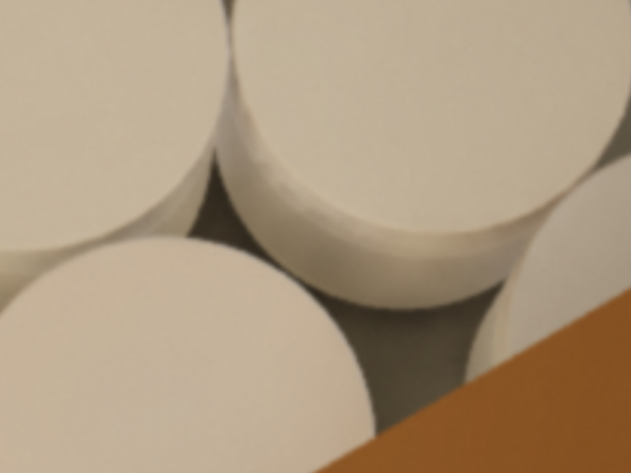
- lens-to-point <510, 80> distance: 86.0 cm
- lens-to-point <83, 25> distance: 85.5 cm
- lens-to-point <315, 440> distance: 83.6 cm
